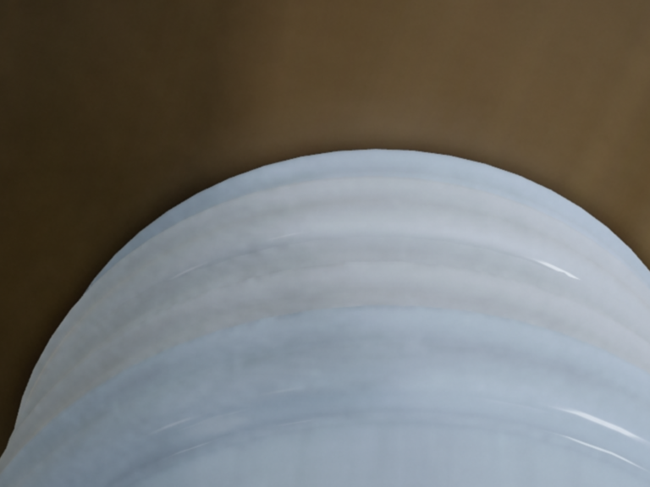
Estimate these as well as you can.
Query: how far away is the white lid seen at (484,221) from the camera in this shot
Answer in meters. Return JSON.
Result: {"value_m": 0.082}
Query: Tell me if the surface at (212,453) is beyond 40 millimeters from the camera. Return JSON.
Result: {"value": true}
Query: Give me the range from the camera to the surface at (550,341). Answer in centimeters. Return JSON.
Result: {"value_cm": 6.9}
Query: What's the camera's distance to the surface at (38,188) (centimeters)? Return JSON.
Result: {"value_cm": 9.6}
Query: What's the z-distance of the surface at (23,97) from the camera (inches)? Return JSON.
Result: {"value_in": 3.6}
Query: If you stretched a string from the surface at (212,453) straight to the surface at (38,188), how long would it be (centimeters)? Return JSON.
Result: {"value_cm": 4.6}
